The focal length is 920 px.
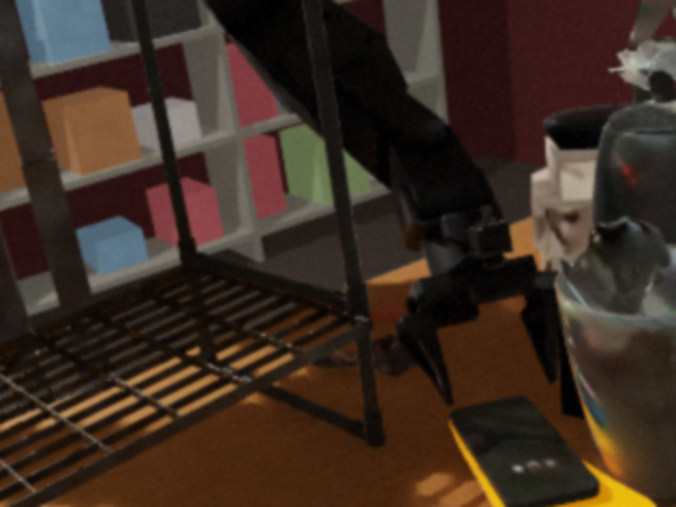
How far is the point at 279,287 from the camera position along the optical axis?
0.840 metres

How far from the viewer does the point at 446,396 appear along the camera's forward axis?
757 mm

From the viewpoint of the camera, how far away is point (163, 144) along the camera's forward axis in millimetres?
901

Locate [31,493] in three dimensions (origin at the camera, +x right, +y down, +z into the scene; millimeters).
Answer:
(-204, 160, 589)

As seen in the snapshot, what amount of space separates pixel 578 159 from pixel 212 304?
43.1 centimetres

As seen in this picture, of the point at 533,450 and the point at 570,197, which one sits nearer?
the point at 533,450

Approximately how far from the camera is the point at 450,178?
2.641 ft

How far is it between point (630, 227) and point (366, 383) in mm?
257

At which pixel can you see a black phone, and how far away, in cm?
(497,426), 76.4 cm

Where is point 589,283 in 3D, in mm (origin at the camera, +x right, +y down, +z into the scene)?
(174, 22, 666)

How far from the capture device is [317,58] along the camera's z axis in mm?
690

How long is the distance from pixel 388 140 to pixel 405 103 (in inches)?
1.43

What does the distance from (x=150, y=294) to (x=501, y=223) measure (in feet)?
1.186

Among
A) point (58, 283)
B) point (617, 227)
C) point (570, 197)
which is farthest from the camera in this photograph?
point (58, 283)

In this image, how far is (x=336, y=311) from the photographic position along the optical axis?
30.99 inches

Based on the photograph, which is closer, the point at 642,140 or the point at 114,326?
the point at 642,140

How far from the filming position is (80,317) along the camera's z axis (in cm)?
87.3

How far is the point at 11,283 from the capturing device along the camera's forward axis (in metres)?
1.185
